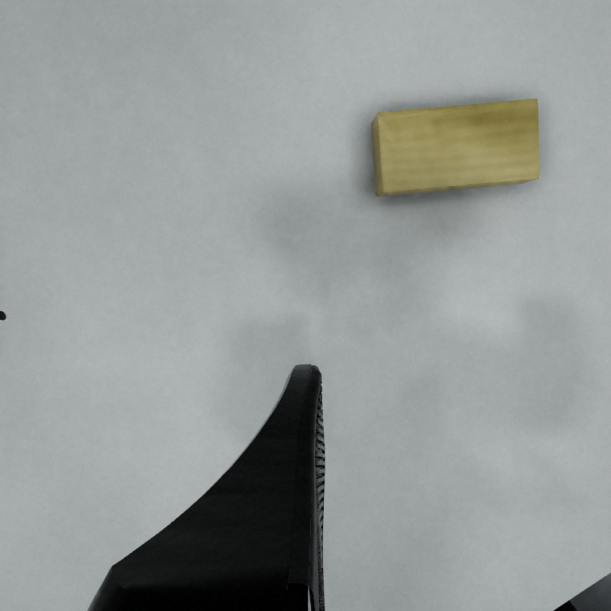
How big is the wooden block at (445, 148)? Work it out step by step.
Real size: about 6.0 cm
Edge pixels: (373, 155), (539, 140)
Size in the image = sqrt((539 - 373)^2 + (155 - 140)^2) = 167 px
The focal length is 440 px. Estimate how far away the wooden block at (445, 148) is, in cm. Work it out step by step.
Distance from the camera = focal length * real size / size in the image = 440 * 6.0 / 167 = 15.8 cm
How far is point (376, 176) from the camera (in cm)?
16.6
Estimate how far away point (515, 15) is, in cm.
16.6
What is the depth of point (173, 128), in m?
0.167
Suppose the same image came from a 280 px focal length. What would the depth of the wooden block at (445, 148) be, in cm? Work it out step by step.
Distance from the camera = focal length * real size / size in the image = 280 * 6.0 / 167 = 10.1 cm
